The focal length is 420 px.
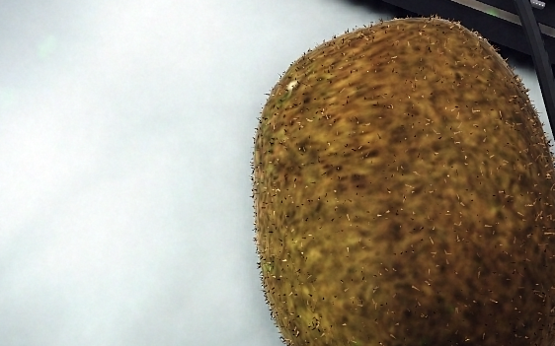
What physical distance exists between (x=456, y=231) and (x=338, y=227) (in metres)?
0.016

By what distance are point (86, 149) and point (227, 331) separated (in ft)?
0.208

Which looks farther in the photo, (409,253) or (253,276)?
(253,276)

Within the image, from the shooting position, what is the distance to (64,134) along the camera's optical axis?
119mm

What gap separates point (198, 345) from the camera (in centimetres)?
10.2

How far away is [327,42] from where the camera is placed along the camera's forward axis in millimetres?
77

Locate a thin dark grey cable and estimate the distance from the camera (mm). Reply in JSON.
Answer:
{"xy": [536, 52], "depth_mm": 82}

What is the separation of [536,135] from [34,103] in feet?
0.412

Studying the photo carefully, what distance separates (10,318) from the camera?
4.12 inches

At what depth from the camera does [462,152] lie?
0.189 ft

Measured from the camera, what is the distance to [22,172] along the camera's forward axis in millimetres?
116

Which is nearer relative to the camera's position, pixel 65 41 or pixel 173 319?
pixel 173 319

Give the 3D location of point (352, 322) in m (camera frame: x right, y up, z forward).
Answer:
(0.010, -0.020, 0.056)

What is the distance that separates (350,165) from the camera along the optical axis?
0.201 feet

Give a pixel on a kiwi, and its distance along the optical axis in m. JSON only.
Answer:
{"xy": [462, 174], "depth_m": 0.057}

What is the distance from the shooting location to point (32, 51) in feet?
0.419

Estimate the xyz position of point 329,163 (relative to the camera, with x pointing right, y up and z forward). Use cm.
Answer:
(0.8, 0.1, 6.3)

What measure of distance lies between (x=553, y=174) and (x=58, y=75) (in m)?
0.127

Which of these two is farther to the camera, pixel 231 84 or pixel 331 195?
pixel 231 84
